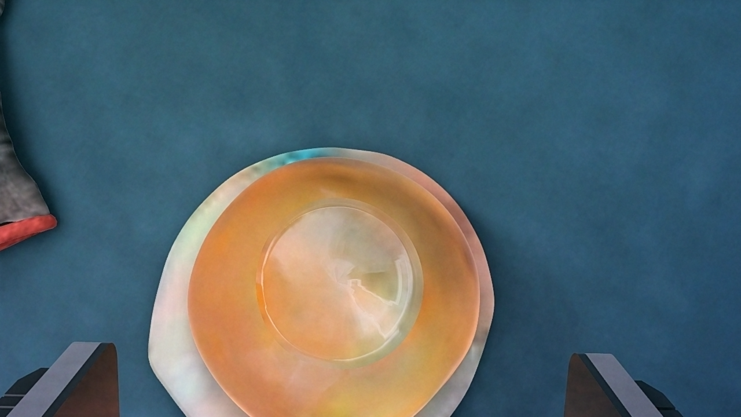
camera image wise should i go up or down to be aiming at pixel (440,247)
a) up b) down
a
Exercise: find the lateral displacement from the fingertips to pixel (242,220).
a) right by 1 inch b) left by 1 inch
b
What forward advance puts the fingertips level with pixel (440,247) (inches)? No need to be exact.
1 inch.
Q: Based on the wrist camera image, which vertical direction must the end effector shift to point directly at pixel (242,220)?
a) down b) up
b
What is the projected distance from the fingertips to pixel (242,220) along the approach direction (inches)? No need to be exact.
1 inch.
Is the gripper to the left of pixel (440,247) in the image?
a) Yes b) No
a
